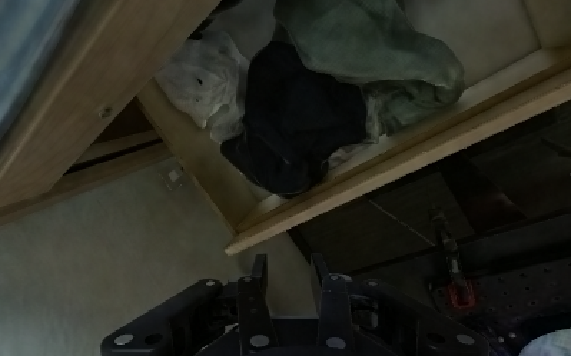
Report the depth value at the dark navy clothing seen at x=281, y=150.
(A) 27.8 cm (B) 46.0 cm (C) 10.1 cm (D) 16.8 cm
B
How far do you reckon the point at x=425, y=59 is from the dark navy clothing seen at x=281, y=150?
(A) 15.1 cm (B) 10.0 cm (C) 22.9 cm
C
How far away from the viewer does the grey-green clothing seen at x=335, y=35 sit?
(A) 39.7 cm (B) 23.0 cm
A
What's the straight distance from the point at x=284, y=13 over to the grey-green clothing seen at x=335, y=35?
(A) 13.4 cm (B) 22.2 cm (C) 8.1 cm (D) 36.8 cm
C
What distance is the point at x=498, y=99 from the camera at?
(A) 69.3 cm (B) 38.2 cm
B
